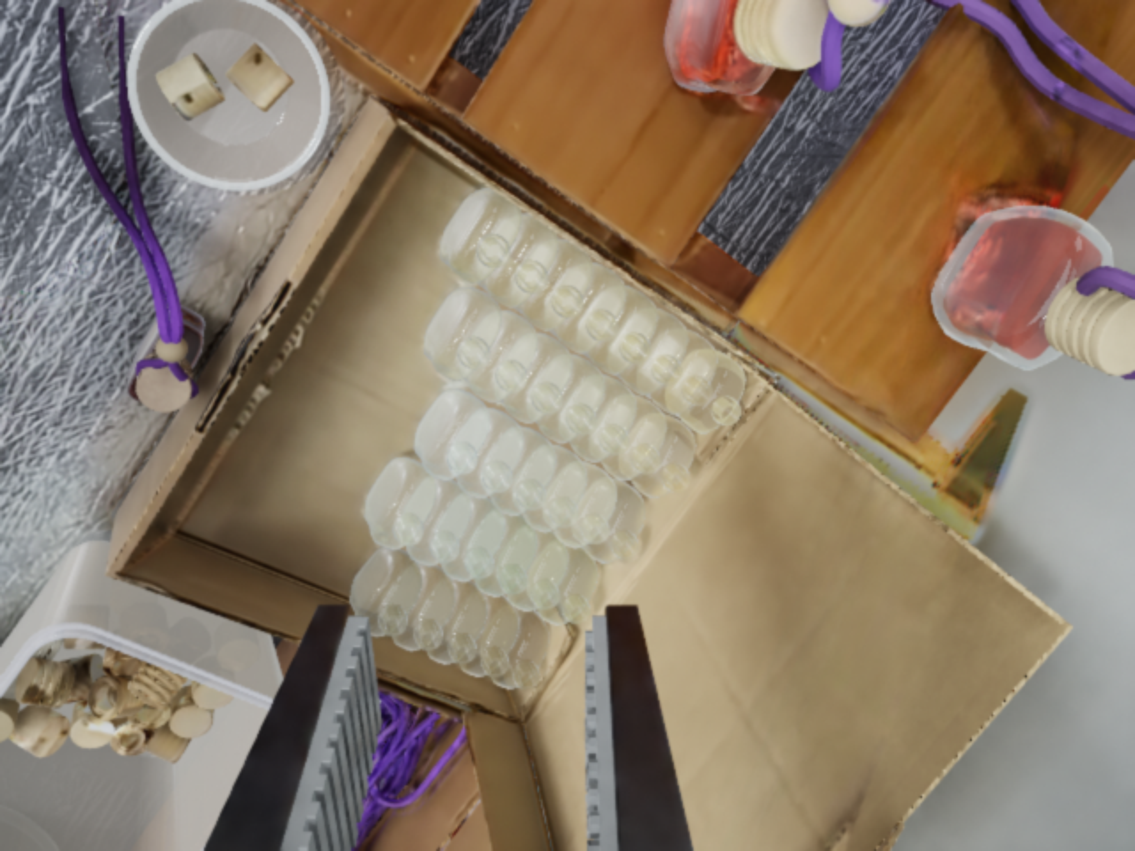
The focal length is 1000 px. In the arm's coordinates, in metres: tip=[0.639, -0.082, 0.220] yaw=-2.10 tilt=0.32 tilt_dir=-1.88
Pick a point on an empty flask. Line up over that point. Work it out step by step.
Empty flask: pixel (486, 233)
Spot straight below the gripper: (320, 249)
Gap right in the picture ≈ 0.064 m
Gap up in the picture ≈ -0.001 m
Picture right, in the arm's axes = (cos(yaw), sin(yaw)) = (cos(-2.10), sin(-2.10)) = (-0.505, -0.863)
Picture up, in the arm's axes = (-sin(yaw), cos(yaw)) = (0.863, -0.505)
Move = gap right × picture right + gap up × picture up = 0.064 × (-0.505, -0.863) + (-0.001) × (0.863, -0.505) = (-0.033, -0.055) m
Goal = tip + move = (0.639, -0.082) + (-0.033, -0.055) = (0.606, -0.137) m
Distance to move = √((-0.033)² + (-0.055)²) = 0.064 m
Lined up already (within 0.02 m)? 0.064 ≥ 0.02, so no
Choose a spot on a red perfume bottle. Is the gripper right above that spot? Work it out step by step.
Red perfume bottle: pixel (981, 286)
Spot straight below the gripper: (320, 249)
Gap right in the picture ≈ 0.147 m
Gap up in the picture ≈ 0.024 m, ignoring height (the point only appears below the landing spot because of the viewpoint)
Picture right, in the arm's axes = (cos(yaw), sin(yaw)) = (cos(-2.10), sin(-2.10)) = (-0.505, -0.863)
Picture up, in the arm's axes = (-sin(yaw), cos(yaw)) = (0.863, -0.505)
Move = gap right × picture right + gap up × picture up = 0.147 × (-0.505, -0.863) + 0.024 × (0.863, -0.505) = (-0.054, -0.139) m
Goal = tip + move = (0.639, -0.082) + (-0.054, -0.139) = (0.585, -0.221) m
Distance to move = √((-0.054)² + (-0.139)²) = 0.149 m
Lined up (within 0.02 m)? 0.149 ≥ 0.02, so no
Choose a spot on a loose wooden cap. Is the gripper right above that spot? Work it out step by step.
Loose wooden cap: pixel (38, 683)
Spot straight below the gripper: (320, 249)
Gap right in the picture ≈ -0.133 m
Gap up in the picture ≈ -0.175 m
Picture right, in the arm's axes = (cos(yaw), sin(yaw)) = (cos(-2.10), sin(-2.10)) = (-0.505, -0.863)
Picture up, in the arm's axes = (-sin(yaw), cos(yaw)) = (0.863, -0.505)
Move = gap right × picture right + gap up × picture up = -0.133 × (-0.505, -0.863) + (-0.175) × (0.863, -0.505) = (-0.084, 0.203) m
Goal = tip + move = (0.639, -0.082) + (-0.084, 0.203) = (0.555, 0.121) m
Distance to move = √((-0.084)² + 0.203²) = 0.220 m
Lined up (within 0.02 m)? 0.220 ≥ 0.02, so no
